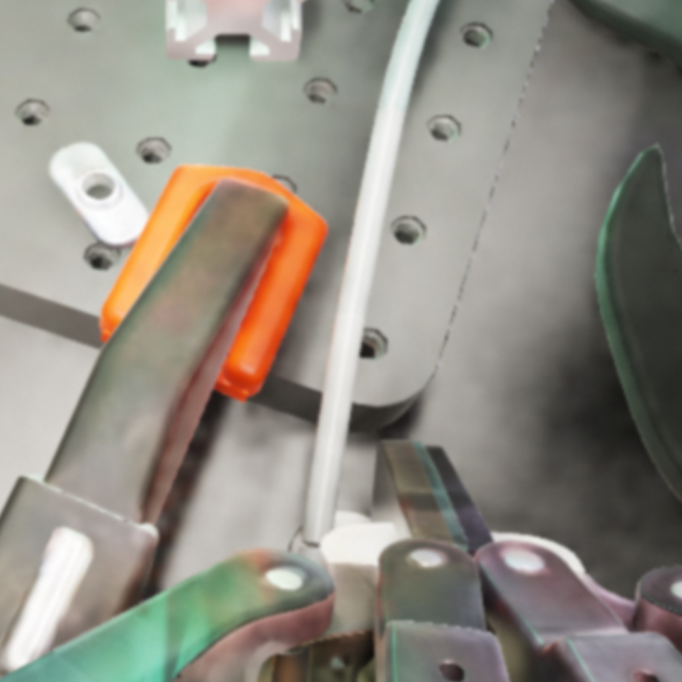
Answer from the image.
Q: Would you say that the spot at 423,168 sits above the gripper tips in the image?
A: yes
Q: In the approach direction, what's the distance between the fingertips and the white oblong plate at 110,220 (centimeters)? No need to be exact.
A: 3
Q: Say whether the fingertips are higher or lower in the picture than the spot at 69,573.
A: higher
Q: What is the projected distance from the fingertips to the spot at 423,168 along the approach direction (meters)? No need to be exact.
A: 0.04
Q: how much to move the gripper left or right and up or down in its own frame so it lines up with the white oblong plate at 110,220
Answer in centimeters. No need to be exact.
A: 5 to the left and 4 up
